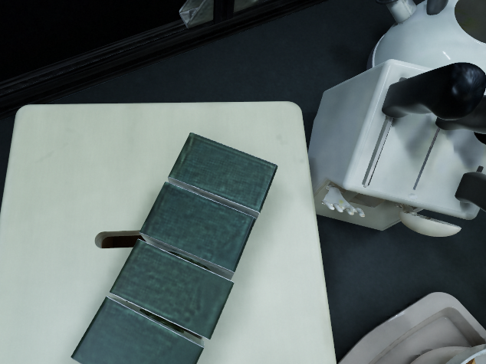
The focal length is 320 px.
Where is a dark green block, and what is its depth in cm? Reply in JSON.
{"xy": [185, 290], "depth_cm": 10.4}
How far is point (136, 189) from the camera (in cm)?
15.4
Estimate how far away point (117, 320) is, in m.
0.101
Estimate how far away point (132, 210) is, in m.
0.151
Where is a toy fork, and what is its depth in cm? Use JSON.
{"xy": [332, 197], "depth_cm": 19.6}
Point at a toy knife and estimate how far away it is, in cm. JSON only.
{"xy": [484, 198], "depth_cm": 14.1}
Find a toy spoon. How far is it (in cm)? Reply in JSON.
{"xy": [438, 228], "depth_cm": 16.6}
